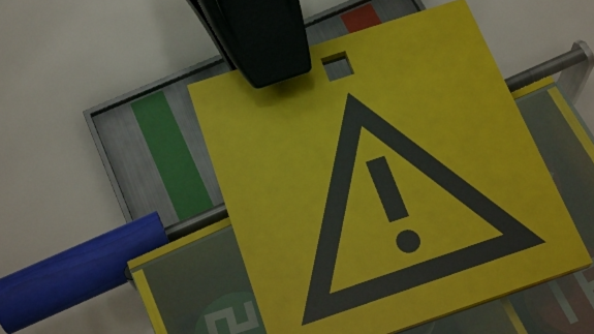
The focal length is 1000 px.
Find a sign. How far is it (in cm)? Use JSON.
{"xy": [358, 170], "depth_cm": 33.8}
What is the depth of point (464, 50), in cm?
35.6
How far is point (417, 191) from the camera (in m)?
0.33
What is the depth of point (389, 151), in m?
0.34
